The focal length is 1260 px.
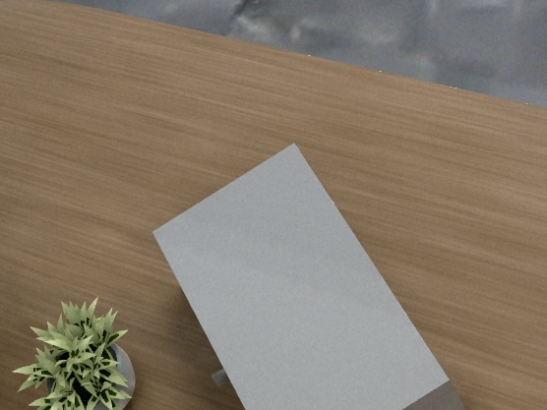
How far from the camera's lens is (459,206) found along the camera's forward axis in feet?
3.379

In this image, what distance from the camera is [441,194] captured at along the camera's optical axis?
1.041 m

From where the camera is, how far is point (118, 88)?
1.213 metres

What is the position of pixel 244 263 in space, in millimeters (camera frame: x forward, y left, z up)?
(972, 22, -45)

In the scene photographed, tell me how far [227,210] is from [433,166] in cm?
18.3

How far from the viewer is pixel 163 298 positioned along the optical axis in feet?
3.539

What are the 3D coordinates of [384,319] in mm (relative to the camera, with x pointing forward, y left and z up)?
(911, -80, -82)

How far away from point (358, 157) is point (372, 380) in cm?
25.5

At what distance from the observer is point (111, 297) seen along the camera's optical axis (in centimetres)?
109.6

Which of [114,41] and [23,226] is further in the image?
[114,41]

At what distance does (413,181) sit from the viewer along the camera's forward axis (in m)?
1.056

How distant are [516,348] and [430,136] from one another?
0.691ft

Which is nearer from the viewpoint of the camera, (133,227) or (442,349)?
(442,349)

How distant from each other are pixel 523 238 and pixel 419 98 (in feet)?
0.556

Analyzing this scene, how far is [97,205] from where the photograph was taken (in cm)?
115.1

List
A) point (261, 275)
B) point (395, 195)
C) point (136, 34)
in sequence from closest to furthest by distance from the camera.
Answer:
point (261, 275) < point (395, 195) < point (136, 34)

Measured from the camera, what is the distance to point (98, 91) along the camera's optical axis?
1.219 m
